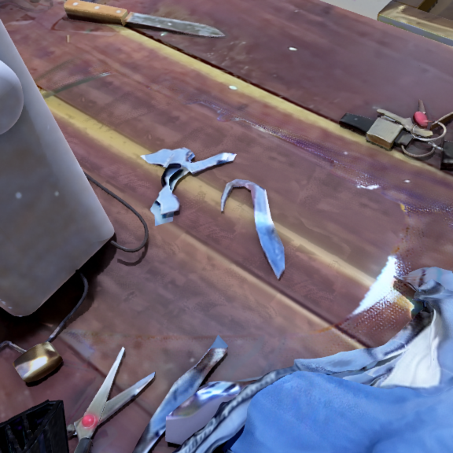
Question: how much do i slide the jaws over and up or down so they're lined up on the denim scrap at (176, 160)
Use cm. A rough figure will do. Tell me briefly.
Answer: Roughly 10cm to the left and 1cm up.

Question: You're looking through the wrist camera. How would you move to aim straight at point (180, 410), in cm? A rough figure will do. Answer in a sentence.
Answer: Shift 7cm to the left and 15cm down.

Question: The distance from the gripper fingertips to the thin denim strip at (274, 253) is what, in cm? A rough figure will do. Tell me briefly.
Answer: Around 30cm, I'd say.

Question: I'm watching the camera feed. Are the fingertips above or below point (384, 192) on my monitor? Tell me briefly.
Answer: The fingertips appear below point (384, 192) in the picture.

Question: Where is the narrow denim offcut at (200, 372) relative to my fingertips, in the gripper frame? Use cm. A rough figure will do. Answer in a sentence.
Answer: The fingertips will meet the narrow denim offcut at (200, 372) after a gripper-frame move of 6cm to the left, 14cm down and 20cm forward.

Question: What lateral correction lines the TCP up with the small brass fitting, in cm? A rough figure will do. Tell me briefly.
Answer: Best guess: 19cm to the left.

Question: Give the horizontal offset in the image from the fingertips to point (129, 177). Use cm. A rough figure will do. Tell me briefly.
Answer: Best guess: 15cm to the left.

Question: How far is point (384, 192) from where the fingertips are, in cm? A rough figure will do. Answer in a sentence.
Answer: That's about 37cm.

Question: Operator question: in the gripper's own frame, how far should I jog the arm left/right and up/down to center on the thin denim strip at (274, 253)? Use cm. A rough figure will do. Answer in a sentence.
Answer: The gripper should go 1cm to the right and 7cm down.

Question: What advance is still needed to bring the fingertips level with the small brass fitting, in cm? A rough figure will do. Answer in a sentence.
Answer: The small brass fitting is 20cm ahead.

